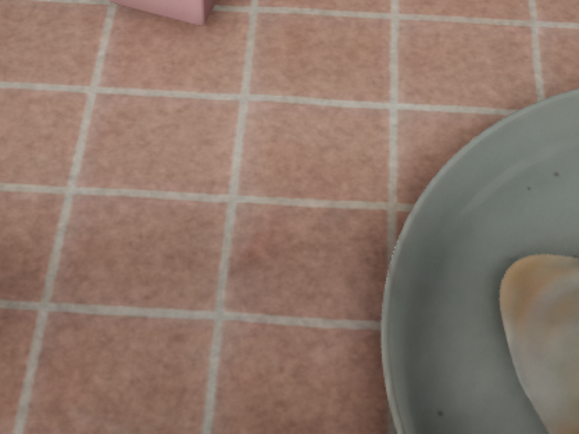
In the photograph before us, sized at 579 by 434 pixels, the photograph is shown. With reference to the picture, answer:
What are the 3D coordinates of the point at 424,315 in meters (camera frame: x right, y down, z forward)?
(0.036, 0.026, 0.276)

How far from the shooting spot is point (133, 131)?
31.7 cm

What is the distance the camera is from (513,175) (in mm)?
302

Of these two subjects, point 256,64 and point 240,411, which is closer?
point 240,411

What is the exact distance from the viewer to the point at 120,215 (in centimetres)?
29.9

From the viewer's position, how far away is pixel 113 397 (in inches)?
10.50

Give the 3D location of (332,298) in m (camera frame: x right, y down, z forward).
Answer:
(0.012, 0.022, 0.284)

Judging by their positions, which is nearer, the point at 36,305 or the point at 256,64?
the point at 36,305

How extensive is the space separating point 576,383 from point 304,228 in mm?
86

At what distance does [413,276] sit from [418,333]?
15mm

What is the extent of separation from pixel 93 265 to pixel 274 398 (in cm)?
6.4

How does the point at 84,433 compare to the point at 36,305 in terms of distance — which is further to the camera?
the point at 36,305

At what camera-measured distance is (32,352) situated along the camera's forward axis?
27.4 centimetres

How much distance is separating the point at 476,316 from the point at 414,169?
54 millimetres

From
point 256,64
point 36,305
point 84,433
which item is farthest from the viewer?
point 256,64

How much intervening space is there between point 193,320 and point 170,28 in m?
0.11

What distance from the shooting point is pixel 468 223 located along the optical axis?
293 millimetres

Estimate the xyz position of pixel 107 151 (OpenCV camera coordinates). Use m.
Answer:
(-0.054, -0.019, 0.312)

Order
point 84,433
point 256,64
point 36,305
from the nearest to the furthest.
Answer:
point 84,433
point 36,305
point 256,64

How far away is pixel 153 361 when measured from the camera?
0.895ft

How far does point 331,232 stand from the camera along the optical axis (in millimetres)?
297

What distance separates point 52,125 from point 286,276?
0.291ft

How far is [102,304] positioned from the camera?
0.926 feet
